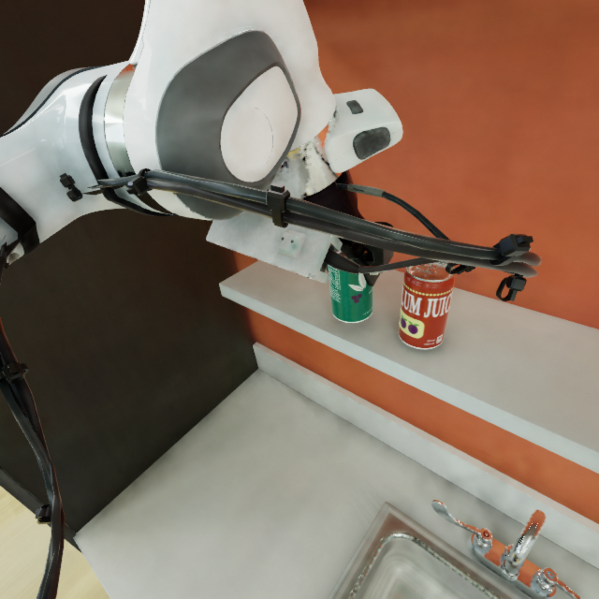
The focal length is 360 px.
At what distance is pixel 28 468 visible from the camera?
0.695 meters

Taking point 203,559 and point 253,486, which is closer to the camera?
point 203,559

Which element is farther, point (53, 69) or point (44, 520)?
point (53, 69)

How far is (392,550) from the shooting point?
78.4 cm

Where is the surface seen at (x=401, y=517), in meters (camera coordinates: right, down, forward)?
(0.217, 0.461, 0.771)

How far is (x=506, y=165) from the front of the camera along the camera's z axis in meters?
0.436

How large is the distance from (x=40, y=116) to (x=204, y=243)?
62.3 cm

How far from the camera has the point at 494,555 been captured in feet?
2.235

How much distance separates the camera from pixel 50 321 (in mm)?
646

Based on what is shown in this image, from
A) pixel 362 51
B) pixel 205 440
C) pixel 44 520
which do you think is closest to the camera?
pixel 44 520

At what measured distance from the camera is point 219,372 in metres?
1.028

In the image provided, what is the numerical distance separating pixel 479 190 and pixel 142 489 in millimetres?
958

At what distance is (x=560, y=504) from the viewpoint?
66.6cm

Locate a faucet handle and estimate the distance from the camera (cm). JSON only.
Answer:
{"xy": [546, 576], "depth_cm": 61.5}

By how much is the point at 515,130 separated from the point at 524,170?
0.047m

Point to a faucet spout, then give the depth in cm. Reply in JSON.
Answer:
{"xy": [515, 561], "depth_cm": 51.6}

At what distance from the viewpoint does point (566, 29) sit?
34.5cm

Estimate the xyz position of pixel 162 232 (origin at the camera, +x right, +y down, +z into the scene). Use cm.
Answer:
(-28.7, -14.0, 76.2)

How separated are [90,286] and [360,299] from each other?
0.519 m
